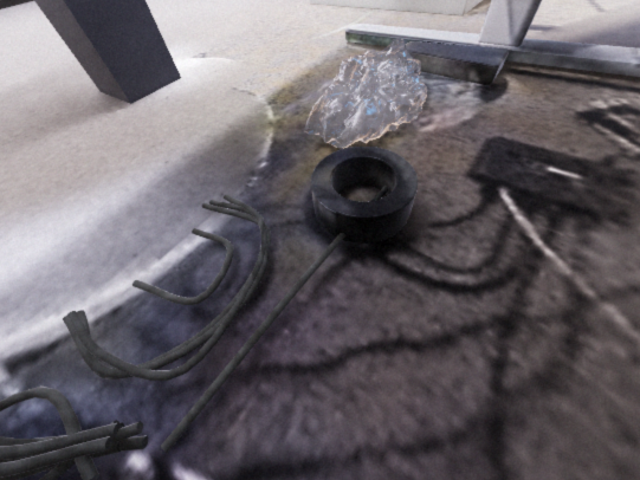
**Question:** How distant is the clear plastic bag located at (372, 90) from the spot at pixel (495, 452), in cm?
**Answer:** about 43.8 cm

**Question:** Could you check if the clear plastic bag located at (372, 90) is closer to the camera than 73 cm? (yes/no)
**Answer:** yes

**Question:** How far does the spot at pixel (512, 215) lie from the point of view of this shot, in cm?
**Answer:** about 31.6 cm

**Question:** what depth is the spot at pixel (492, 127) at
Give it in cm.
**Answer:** about 41.7 cm

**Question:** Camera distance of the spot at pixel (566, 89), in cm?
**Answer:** about 46.5 cm

